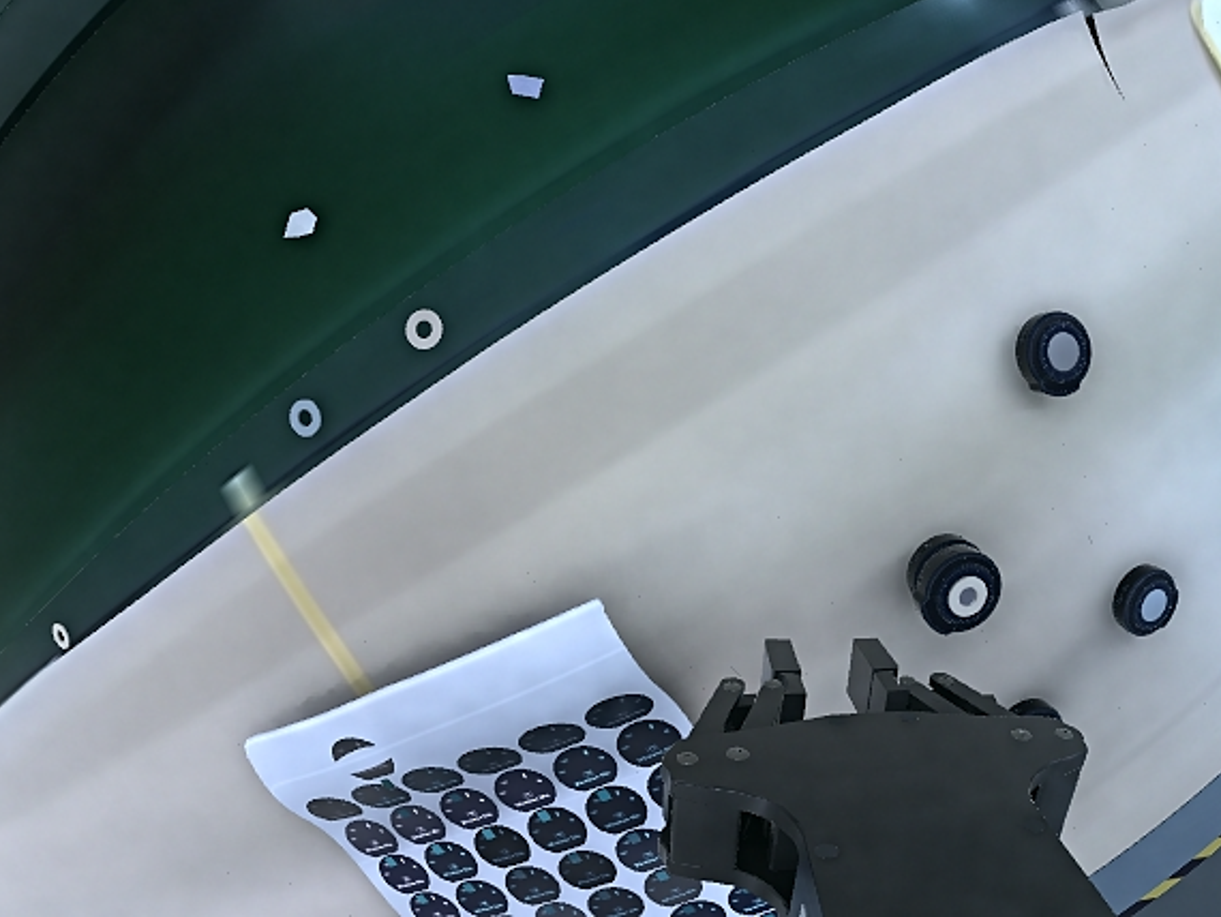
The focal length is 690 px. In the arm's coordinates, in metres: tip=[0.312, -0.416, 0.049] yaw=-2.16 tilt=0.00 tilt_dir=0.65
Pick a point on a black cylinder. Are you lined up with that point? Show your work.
Black cylinder: pixel (926, 598)
Going straight down, the gripper lands at: (790, 602)
Error right in the picture ≈ 0.042 m
Error up in the picture ≈ 0.010 m
Picture right, in the arm's axes = (cos(yaw), sin(yaw)) = (cos(-2.16), sin(-2.16)) = (-0.556, -0.831)
Picture up, in the arm's axes = (-sin(yaw), cos(yaw)) = (0.831, -0.556)
Move = error right × picture right + error up × picture up = 0.042 × (-0.556, -0.831) + 0.010 × (0.831, -0.556) = (-0.015, -0.040) m
Target = tip + move = (0.312, -0.416) + (-0.015, -0.040) = (0.297, -0.456) m
Distance to move = √((-0.015)² + (-0.040)²) = 0.043 m
Lined up (within 0.02 m)? 0.043 ≥ 0.02, so no
